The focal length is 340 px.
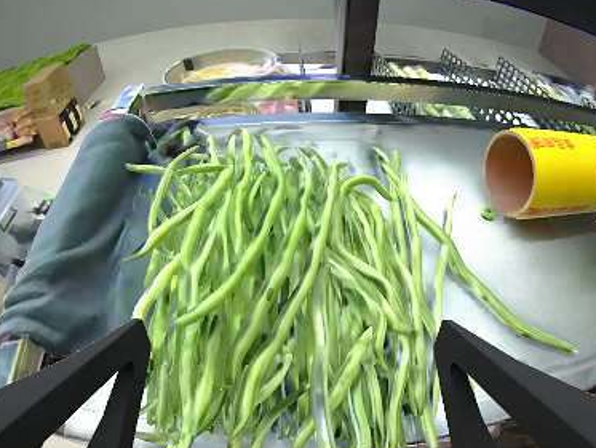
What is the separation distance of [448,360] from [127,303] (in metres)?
0.243

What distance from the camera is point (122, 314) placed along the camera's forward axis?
24.3cm

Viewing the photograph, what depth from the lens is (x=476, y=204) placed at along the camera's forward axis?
0.326 metres

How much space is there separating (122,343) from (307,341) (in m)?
0.130

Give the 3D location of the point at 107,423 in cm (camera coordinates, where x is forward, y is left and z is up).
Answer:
(8.0, 5.8, -5.9)

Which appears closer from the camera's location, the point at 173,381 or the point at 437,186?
the point at 173,381

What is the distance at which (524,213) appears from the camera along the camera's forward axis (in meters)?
0.276

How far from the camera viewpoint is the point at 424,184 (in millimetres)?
345

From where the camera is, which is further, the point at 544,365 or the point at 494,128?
the point at 494,128

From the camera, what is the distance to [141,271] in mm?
272

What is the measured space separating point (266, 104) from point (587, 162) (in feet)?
2.070

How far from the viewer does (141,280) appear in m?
0.266

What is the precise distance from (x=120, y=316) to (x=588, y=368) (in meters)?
0.397

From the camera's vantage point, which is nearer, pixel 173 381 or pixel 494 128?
pixel 173 381

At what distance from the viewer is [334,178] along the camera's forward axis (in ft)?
0.938

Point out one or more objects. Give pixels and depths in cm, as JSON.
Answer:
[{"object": "loose green bean", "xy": [323, 397], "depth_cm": 16.4}]

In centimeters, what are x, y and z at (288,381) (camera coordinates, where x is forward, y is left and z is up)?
(19.2, 0.6, -9.5)

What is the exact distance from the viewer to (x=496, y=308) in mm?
237
